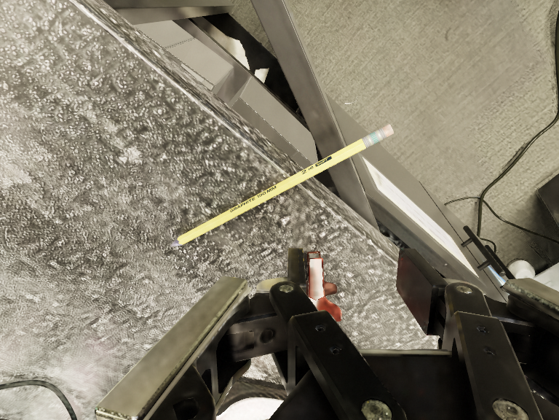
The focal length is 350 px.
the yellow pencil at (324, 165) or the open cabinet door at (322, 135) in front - the yellow pencil
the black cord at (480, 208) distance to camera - 48 inches
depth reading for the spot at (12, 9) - 8 inches
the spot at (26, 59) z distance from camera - 8 inches
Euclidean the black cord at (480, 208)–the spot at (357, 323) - 43 inches
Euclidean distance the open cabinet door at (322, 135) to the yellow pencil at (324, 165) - 2 inches
